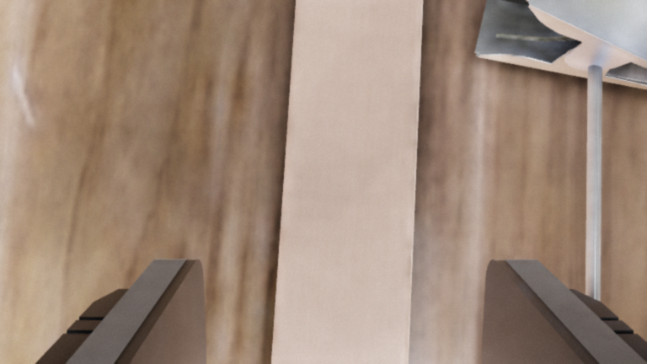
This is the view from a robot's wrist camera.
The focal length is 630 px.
Please report the distance between the lens and point [16, 11]. Reply in plain English. -> Relative to the camera, point [16, 11] sits at a depth of 15 centimeters.
How much farther forward along the gripper's pointing direction is point [449, 275] than the fingertips? Reply in plain English. -> The forward distance from the fingertips along the gripper's pointing direction to point [449, 275] is 4 centimeters.
Which way is point [293, 178] from the hand, and how far along each of the hand's axes? Reply in plain English. -> Seen from the gripper's frame, the fingertips reach point [293, 178] by moving 1 centimeter left, 2 centimeters up and 4 centimeters forward.
Point [16, 11] left of the gripper? Write 1 for yes and 0 for no. -> 1
Are you pointing at point [449, 275] closely enough that the miss is under 1 centimeter? Write 1 for yes and 0 for no. -> 0
